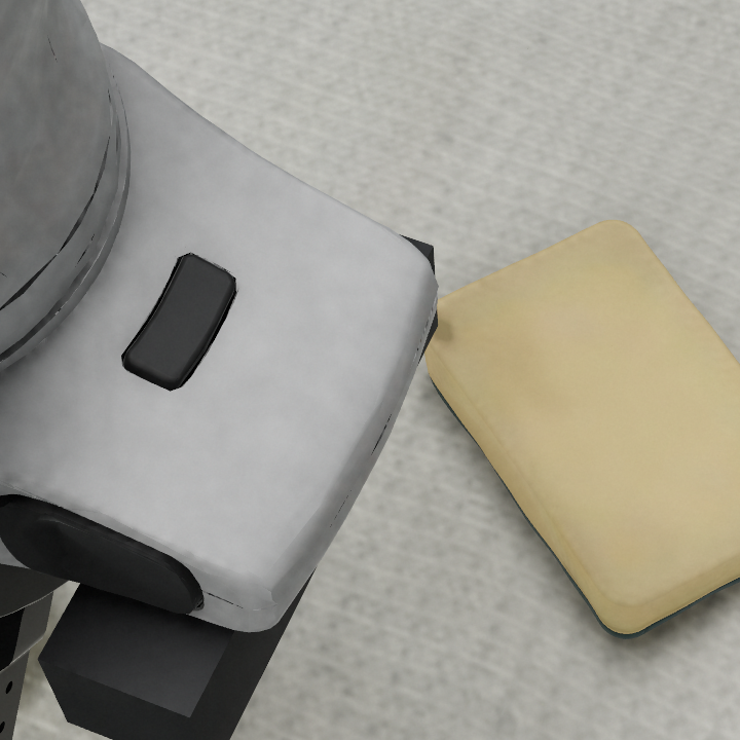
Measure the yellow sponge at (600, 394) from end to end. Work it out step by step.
True size ≈ 11.7 cm
Opposite edges: (509, 265), (734, 584)
Size in pixels = √((734 − 509)² + (584 − 265)²) = 390 px
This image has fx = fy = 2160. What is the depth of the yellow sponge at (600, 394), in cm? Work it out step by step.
Distance from the camera = focal length × true size ÷ size in pixels = 2160 × 11.7 ÷ 390 = 64.8 cm
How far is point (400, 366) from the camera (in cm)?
32.6
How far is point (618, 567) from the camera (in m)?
0.590
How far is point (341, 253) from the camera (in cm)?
32.7
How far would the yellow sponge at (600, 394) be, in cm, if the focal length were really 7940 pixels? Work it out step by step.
Distance from the camera = focal length × true size ÷ size in pixels = 7940 × 11.7 ÷ 390 = 238.2 cm
